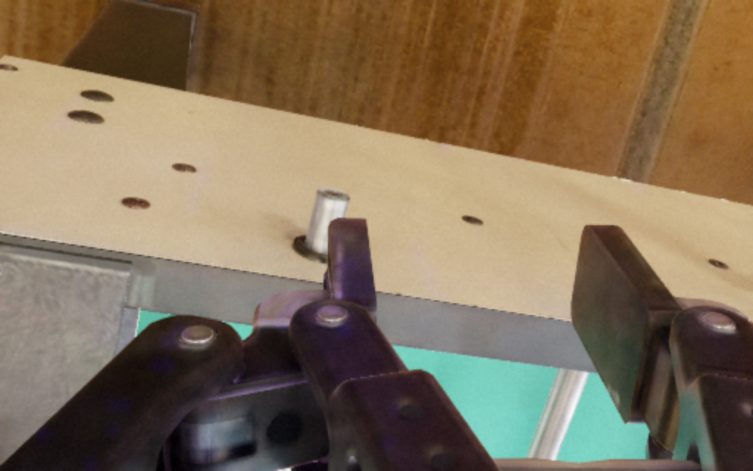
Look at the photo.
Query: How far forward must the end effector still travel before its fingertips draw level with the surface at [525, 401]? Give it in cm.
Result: 31
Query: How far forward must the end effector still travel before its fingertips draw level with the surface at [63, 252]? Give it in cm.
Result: 17
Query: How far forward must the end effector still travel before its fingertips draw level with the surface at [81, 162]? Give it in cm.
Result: 27
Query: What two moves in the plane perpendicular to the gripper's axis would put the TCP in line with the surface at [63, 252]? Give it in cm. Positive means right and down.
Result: [-14, 7]
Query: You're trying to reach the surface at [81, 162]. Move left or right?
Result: left
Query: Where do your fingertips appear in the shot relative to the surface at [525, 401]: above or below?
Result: above
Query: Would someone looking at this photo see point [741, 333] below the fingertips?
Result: yes
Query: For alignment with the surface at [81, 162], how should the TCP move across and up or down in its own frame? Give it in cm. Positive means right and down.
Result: [-15, 7]
